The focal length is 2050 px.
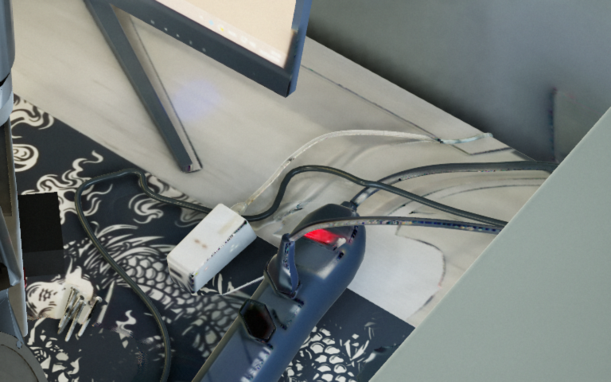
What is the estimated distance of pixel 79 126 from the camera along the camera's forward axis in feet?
5.204

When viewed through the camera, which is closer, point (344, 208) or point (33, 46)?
point (344, 208)

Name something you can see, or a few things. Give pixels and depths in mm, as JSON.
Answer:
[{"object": "black power cable", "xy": [389, 178], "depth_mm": 1527}, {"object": "white cable", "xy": [388, 134], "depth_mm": 1573}, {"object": "computer monitor", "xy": [254, 54], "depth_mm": 1492}, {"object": "soldering iron cord", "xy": [127, 278], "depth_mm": 1481}, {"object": "white plug adapter", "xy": [217, 234], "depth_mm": 1477}]

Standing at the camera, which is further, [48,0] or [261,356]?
[48,0]

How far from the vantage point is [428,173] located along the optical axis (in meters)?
1.536

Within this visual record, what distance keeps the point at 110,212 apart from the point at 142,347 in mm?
128

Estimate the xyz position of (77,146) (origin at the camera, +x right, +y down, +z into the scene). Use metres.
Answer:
(-0.175, -0.034, 1.570)

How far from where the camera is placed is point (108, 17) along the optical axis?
1.645 m

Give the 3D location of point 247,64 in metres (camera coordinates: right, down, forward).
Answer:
(-0.042, -0.093, 1.500)

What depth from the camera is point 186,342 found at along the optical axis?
1.452 metres

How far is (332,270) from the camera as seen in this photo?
1.450m

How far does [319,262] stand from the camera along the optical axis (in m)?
1.449

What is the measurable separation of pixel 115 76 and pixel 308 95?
154 millimetres

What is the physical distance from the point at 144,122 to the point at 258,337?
260 millimetres

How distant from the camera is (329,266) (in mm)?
1449

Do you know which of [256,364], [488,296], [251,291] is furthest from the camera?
[251,291]

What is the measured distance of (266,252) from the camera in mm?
1507

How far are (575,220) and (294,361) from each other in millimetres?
498
